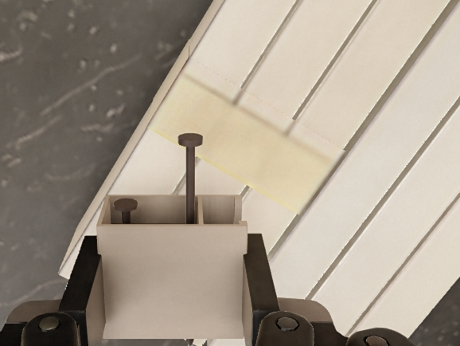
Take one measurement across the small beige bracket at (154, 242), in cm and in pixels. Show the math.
Actual size ≈ 4.1 cm
Opposite edges: (97, 242), (247, 242)
Size in pixels = 247 - 97 = 150 px
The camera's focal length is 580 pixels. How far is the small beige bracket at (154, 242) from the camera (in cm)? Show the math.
Depth = focal length · actual size / size in pixels = 580 · 4.1 / 150 = 15.9 cm
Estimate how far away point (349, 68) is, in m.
0.20
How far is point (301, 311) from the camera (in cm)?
13.8
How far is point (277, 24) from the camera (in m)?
0.19
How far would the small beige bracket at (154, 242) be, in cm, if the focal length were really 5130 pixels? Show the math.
Depth = focal length · actual size / size in pixels = 5130 · 4.1 / 150 = 140.2 cm
